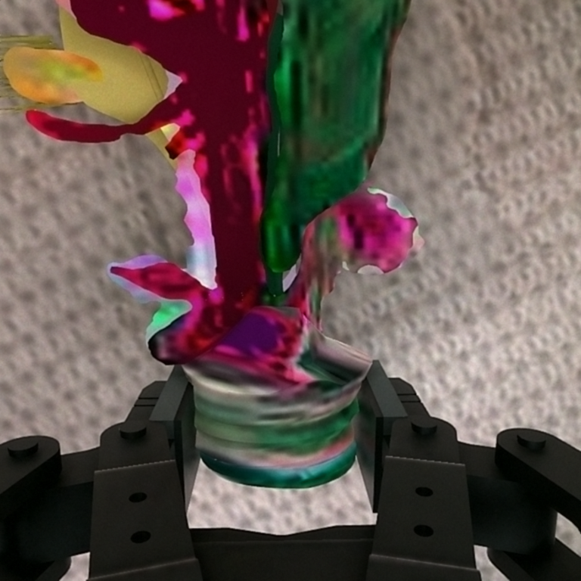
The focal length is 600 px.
### What's the distance to the spot at pixel <447, 409> from the camera position?
A. 20 cm
B. 11 cm
C. 67 cm
D. 37 cm
A

### From where this photo was taken, how far away is the spot at pixel <577, 312>?
A. 10 cm
B. 2 cm
C. 19 cm
D. 5 cm
C

### Out of the spot at pixel <162, 412> and the spot at pixel <341, 243>, which is closer in?
A. the spot at pixel <162, 412>
B. the spot at pixel <341, 243>
A

### Which has the larger depth value, the spot at pixel <29, 548> or the spot at pixel <504, 108>?
A. the spot at pixel <504, 108>
B. the spot at pixel <29, 548>
A

